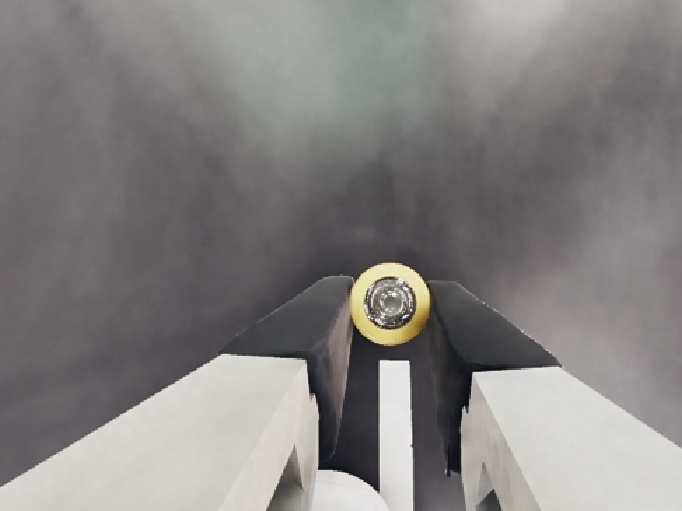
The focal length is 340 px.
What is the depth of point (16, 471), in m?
0.10
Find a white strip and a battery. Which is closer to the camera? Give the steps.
White strip: pixel (395, 496), depth: about 9.3 cm
Battery: pixel (401, 298), depth: about 5.9 cm
Compare the depths: 5.9 < 9.3
Answer: battery
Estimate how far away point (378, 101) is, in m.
0.13
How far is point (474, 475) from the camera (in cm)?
4.0
